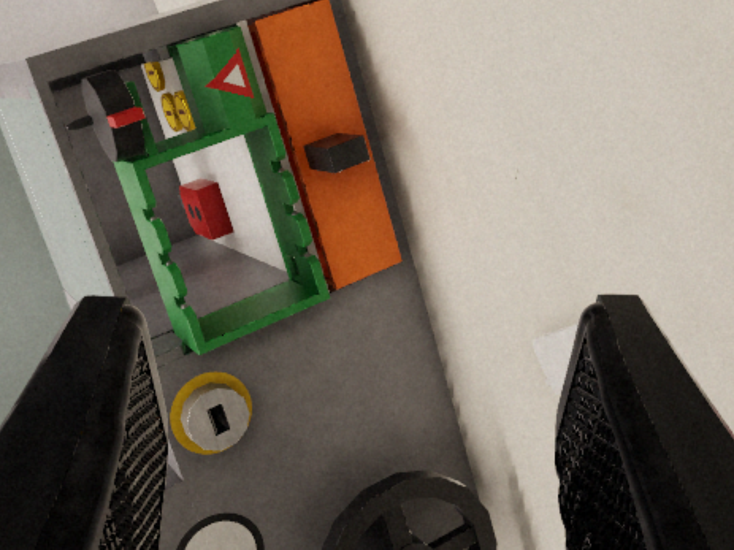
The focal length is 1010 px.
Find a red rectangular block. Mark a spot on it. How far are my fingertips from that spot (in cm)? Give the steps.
Where the fingertips would meet: at (364, 362), depth ≈ 10.8 cm
Red rectangular block: at (216, 219), depth ≈ 49.1 cm
Forward = object depth - fingertip depth = 49.1 - 10.8 = 38.3 cm
Right of the fingertips ≈ -6.9 cm
Down from the fingertips ≈ -3.2 cm
Straight-line distance = √(forward² + right² + down²) = √(38.3² + (-6.9)² + (-3.2)²) = 39.0 cm
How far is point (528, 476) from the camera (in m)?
0.42
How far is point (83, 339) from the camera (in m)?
0.10
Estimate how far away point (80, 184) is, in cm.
36.8
